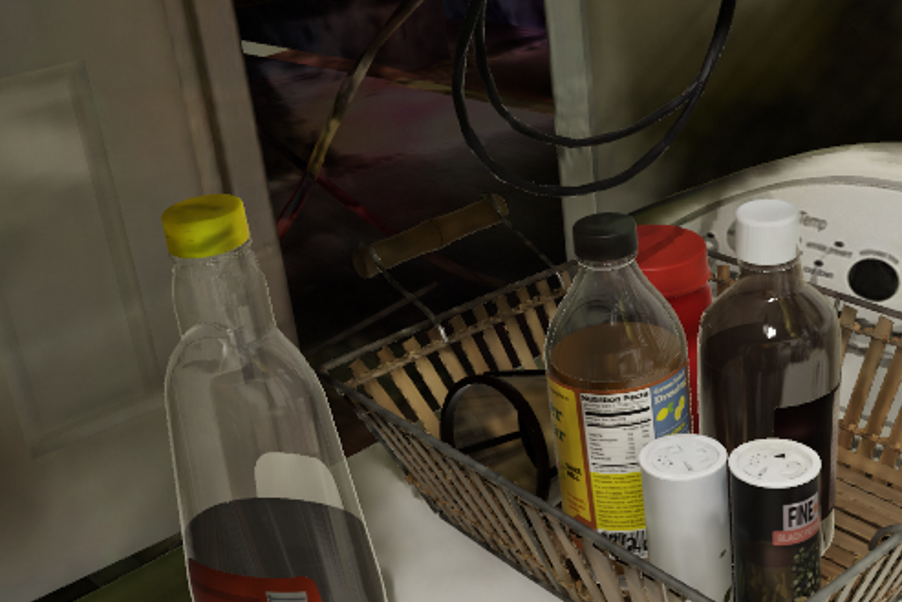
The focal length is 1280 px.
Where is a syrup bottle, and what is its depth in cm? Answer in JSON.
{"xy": [284, 562], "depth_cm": 56.3}
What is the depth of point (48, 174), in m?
1.77
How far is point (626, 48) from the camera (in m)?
1.23
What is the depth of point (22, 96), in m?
1.73
